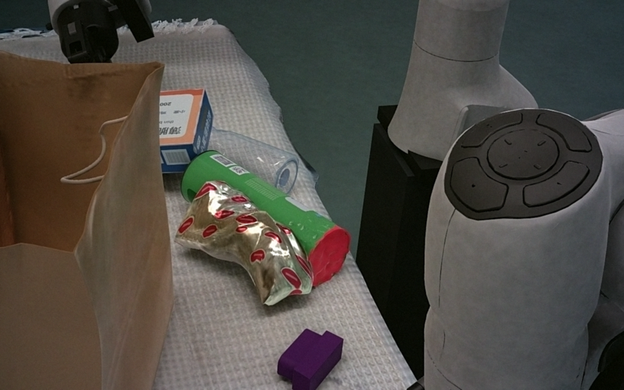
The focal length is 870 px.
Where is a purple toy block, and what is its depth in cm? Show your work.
Location: (310, 367)
Opposite edges: (292, 343), (329, 373)
Apparent size = √((329 - 292)² + (373 - 343)²) = 48 px
True size ≈ 4.5 cm
Depth = focal length · true size / apparent size = 870 · 4.5 / 48 = 81.6 cm
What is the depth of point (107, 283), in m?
0.586
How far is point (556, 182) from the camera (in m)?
0.377
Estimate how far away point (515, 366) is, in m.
0.433
